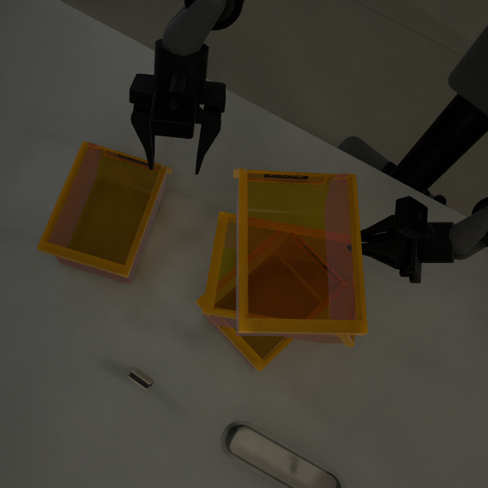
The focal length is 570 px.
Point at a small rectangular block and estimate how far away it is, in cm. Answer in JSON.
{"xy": [149, 382], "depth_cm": 91.9}
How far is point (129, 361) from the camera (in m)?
0.980
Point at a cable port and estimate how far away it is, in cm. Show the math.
Pixel: (260, 450)
Edges: (271, 481), (291, 446)
Size in pixels = sqrt((291 - 271)**2 + (481 - 446)**2) = 40 px
Actual size ~ 6.6 cm
Depth = focal length * actual size / size in pixels = 570 * 6.6 / 40 = 94.0 cm
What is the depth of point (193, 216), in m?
1.078
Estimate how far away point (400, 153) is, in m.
2.061
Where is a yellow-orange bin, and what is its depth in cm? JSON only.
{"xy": [296, 247], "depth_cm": 81.1}
